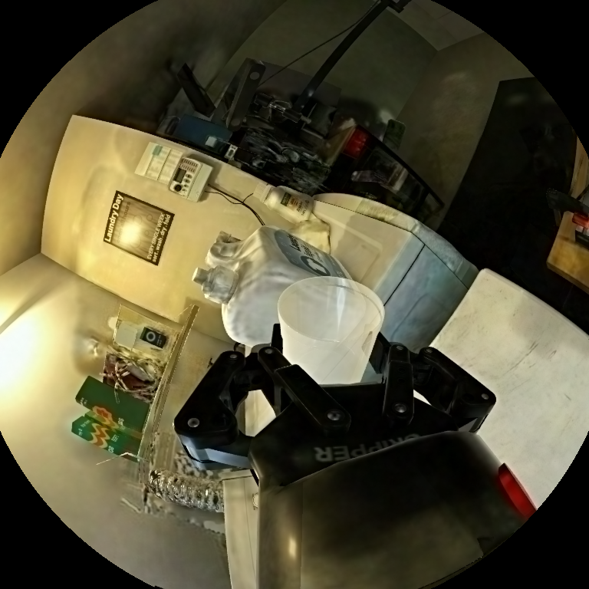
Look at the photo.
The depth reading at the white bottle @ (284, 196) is 30.0 inches.
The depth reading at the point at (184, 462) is 21.8 inches.
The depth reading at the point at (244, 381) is 4.3 inches.
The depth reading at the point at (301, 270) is 11.6 inches.
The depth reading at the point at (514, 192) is 31.7 inches.
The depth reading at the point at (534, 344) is 5.7 inches.
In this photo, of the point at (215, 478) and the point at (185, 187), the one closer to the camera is the point at (215, 478).
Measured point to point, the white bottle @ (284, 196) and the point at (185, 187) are 19.0 inches apart.
